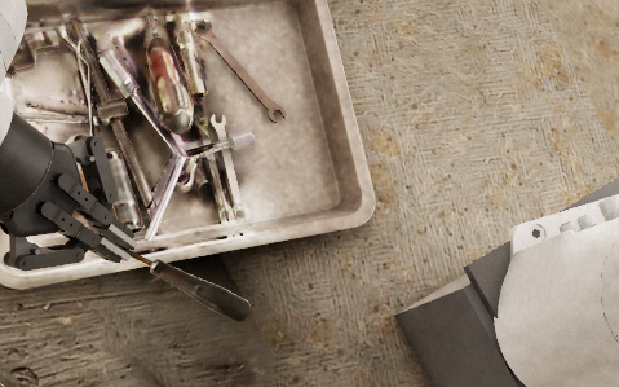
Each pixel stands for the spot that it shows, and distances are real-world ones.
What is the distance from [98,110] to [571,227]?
472 mm

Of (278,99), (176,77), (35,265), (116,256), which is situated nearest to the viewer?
(35,265)

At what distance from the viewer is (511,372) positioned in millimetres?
708

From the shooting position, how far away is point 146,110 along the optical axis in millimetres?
877

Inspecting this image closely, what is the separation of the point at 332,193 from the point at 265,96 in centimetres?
12.7

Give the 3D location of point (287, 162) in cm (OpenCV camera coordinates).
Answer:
(-2.3, -3.3, 91.2)

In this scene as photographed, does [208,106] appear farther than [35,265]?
Yes

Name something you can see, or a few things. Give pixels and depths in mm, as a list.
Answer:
- small spanner [213, 40]: 923 mm
- dark handled screwdriver [199, 289]: 767 mm

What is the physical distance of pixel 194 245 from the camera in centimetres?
83.7

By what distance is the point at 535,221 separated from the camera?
734 millimetres

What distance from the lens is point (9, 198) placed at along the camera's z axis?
25.31 inches

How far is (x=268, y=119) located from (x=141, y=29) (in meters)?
0.16

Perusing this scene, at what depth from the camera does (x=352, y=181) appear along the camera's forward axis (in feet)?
2.96

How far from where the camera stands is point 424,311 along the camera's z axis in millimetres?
814

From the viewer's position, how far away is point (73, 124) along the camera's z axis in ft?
2.86

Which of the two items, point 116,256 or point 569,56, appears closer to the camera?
point 116,256

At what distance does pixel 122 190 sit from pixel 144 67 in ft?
0.47

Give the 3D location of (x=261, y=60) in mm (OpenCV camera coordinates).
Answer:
(-52, -146, 936)
